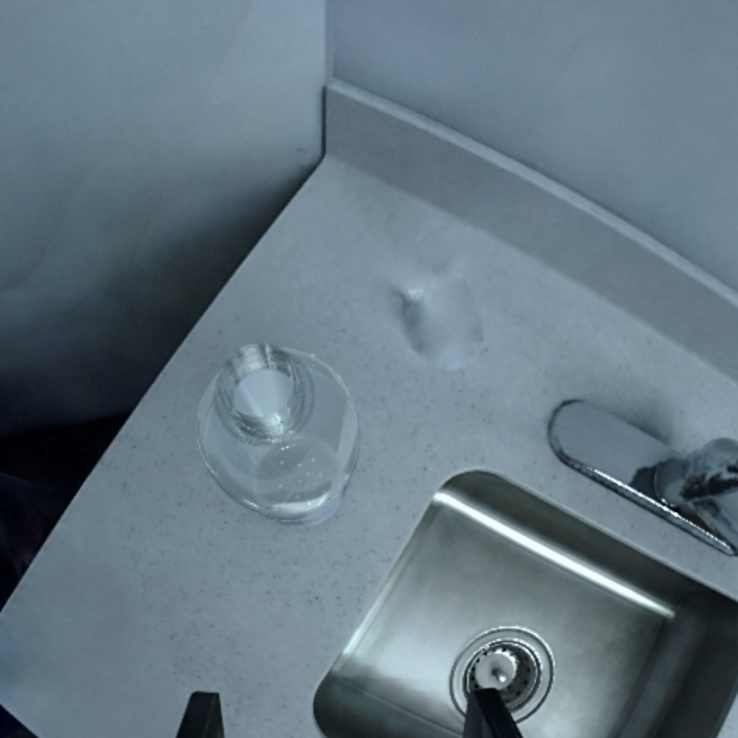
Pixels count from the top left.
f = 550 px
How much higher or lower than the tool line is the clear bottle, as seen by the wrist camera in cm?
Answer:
up: 6.3
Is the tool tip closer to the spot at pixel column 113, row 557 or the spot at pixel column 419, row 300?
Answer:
spot at pixel column 113, row 557
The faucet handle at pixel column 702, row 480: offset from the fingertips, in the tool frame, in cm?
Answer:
right: 28.6, down: 2.5, forward: 22.8
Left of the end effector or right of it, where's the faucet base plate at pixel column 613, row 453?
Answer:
right
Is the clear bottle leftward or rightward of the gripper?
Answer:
left
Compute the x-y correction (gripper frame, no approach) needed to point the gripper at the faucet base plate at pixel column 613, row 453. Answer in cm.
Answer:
right: 24.2, down: 1.7
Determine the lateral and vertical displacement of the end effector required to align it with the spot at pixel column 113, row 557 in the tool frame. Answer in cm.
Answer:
left: 17.9, down: 9.7
